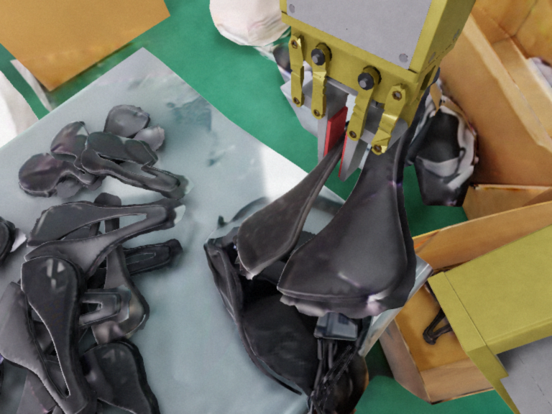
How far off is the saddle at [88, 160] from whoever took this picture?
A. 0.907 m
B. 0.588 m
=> B.
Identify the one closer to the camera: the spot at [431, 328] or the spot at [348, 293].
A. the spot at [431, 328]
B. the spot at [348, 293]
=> B.
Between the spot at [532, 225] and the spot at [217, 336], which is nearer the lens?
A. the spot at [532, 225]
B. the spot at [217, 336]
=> B.
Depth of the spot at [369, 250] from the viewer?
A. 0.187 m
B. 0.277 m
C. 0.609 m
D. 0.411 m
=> A.
